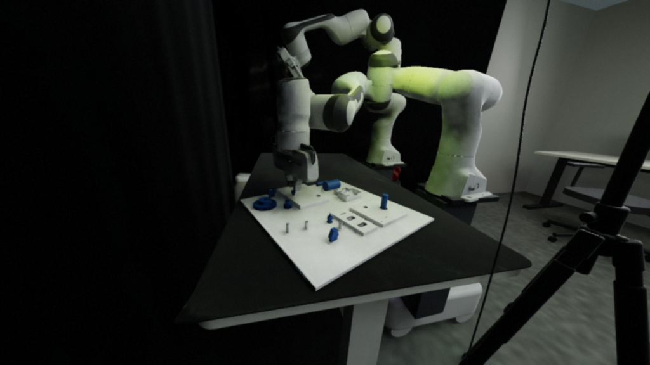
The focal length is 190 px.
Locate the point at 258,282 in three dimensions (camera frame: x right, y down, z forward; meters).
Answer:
(-0.102, 0.154, 0.299)

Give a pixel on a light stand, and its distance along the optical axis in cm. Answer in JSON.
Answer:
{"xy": [636, 352], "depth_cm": 28.0}

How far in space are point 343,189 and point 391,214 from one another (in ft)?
0.675

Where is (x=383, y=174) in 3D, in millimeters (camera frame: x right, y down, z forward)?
(337, -46, 1129)

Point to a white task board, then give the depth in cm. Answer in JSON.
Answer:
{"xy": [302, 239], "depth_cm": 40.0}

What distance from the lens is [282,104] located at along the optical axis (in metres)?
0.477

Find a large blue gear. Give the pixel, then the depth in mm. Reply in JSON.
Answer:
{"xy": [262, 204], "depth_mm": 518}

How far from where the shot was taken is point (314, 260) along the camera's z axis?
13.48 inches

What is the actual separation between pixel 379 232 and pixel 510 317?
274 mm

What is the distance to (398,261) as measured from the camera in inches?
14.14

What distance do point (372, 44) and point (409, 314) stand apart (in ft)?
4.265

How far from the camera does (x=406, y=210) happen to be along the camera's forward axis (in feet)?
1.824

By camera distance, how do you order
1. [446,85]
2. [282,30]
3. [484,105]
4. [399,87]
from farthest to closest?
[282,30] > [399,87] > [484,105] > [446,85]

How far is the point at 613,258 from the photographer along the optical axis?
0.984 ft

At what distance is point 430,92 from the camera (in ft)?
2.221

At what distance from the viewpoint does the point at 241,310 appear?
25.5cm

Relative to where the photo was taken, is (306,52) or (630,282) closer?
(630,282)

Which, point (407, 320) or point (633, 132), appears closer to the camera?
point (633, 132)

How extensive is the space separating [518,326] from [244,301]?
48.4 cm

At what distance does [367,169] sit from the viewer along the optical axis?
1.025m
